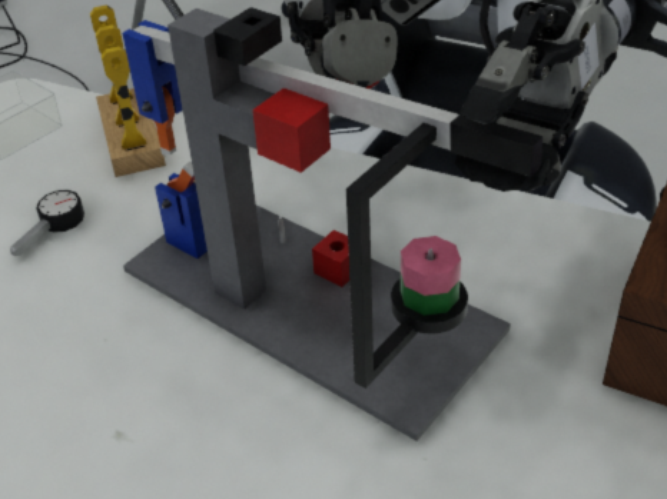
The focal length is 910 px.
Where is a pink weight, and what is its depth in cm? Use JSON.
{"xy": [437, 283], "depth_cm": 63.5}
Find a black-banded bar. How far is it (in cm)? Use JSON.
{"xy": [120, 75], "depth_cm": 92.0}
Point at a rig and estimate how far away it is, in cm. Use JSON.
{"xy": [299, 310], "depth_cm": 78.2}
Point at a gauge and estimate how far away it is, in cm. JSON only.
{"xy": [56, 216], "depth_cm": 90.1}
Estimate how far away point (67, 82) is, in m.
2.529
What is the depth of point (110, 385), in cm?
75.2
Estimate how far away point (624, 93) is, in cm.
225.5
